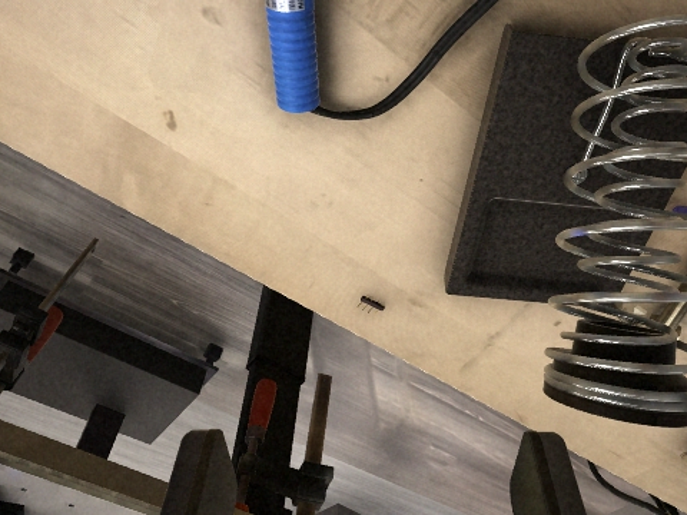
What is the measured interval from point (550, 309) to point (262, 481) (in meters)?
0.408

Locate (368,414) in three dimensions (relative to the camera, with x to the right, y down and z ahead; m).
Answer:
(0.088, 0.544, 1.943)

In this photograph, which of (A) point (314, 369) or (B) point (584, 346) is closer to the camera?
(B) point (584, 346)

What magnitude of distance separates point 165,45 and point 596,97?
0.157 m

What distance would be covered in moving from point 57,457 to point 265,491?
0.240 meters

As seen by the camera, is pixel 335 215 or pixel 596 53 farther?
pixel 335 215

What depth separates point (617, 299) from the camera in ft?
0.480

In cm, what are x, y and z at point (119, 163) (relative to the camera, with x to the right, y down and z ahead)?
(-9.9, -4.1, 25.3)

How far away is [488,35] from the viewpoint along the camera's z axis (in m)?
0.206

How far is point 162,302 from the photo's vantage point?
5.397ft

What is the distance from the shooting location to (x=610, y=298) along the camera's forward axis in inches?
5.79

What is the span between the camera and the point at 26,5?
212mm

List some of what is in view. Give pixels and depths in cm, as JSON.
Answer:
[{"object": "blue soldering iron", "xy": [288, 66], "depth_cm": 20.1}, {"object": "soldering iron holder", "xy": [543, 223], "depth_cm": 24.6}]

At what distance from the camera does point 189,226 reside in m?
0.274

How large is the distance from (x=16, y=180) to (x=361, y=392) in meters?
1.159

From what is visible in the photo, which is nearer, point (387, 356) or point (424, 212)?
point (424, 212)

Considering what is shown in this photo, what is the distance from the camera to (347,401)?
1902 mm

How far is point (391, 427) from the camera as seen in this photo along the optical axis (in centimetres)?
198.6
